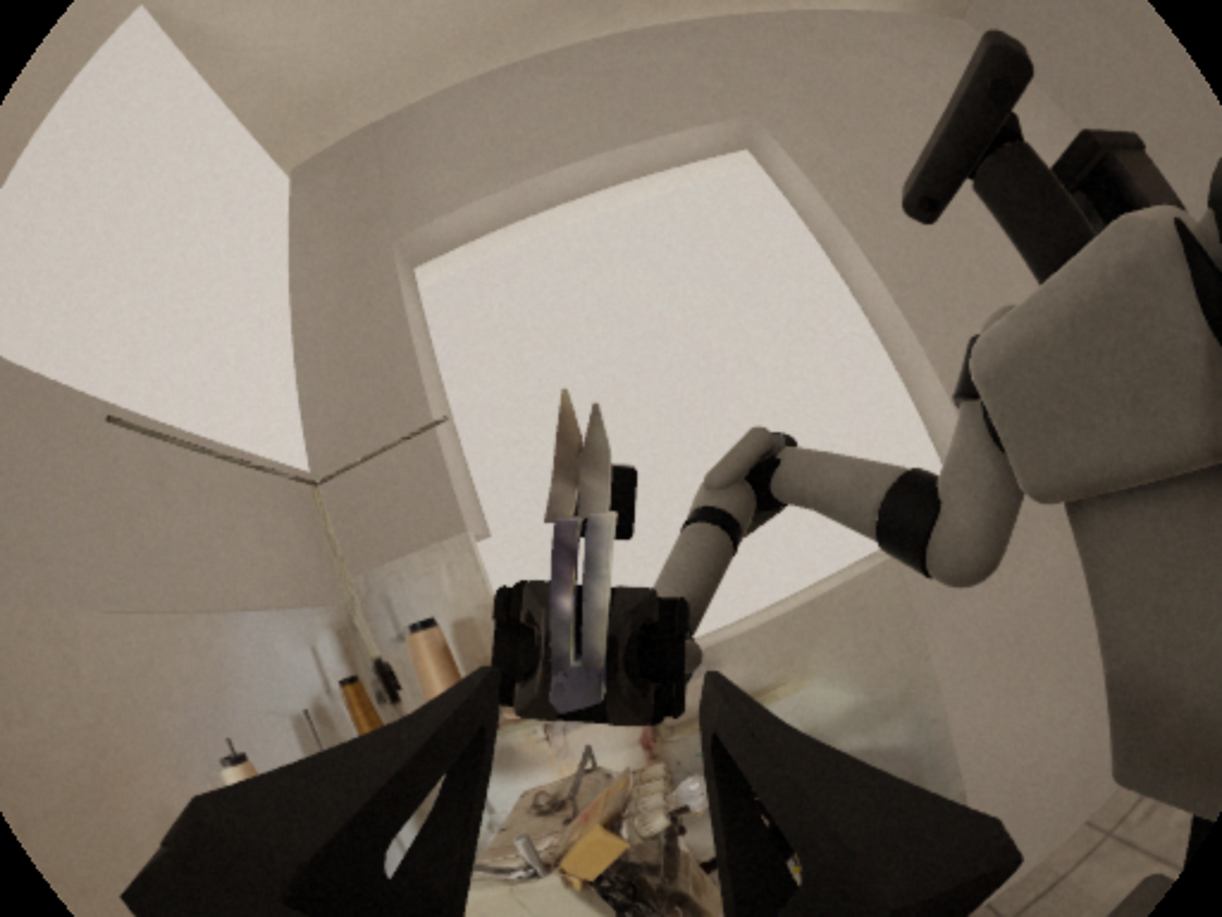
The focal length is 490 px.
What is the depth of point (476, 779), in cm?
8.1
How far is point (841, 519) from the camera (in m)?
0.446
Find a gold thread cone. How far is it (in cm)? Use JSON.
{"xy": [366, 724], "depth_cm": 53.6}
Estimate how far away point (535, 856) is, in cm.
23.3
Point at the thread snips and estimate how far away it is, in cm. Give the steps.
Position in the image: (571, 681)
Edges: (551, 550), (613, 555)
Size in pixels = √((613 − 551)² + (555 − 550)²) = 62 px
True size ≈ 1.9 cm
Depth = focal length × true size ÷ size in pixels = 490 × 1.9 ÷ 62 = 15.0 cm
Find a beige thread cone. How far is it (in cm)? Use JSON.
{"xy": [423, 655], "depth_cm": 61.8}
